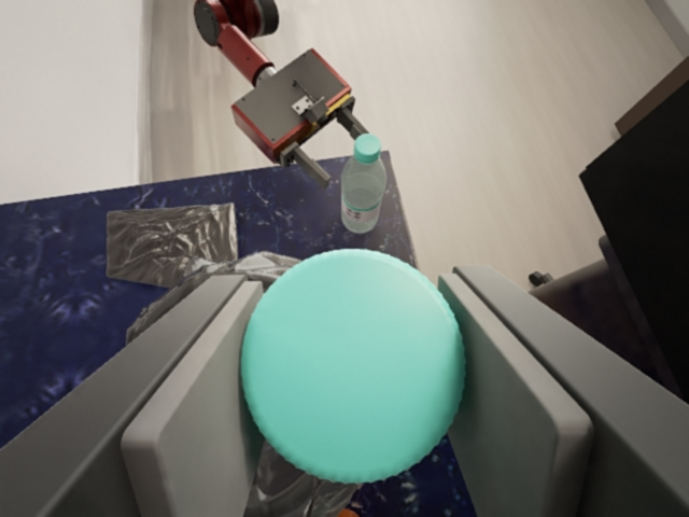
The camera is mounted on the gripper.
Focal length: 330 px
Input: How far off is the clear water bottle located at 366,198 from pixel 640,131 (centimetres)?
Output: They're about 29.1 cm apart.
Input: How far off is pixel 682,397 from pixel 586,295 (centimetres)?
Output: They're about 10.8 cm apart.
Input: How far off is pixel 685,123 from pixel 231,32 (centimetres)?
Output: They're about 50.1 cm apart.
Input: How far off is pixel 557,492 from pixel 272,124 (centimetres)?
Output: They're about 47.6 cm apart.
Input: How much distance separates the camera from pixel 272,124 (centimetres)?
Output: It's 44.6 cm away.
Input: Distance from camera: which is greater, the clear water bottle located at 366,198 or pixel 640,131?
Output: Looks like the clear water bottle located at 366,198.
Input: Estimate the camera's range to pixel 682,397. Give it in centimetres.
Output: I'd say 23.3 cm.
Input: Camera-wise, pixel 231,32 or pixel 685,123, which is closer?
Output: Pixel 685,123 sits closer.
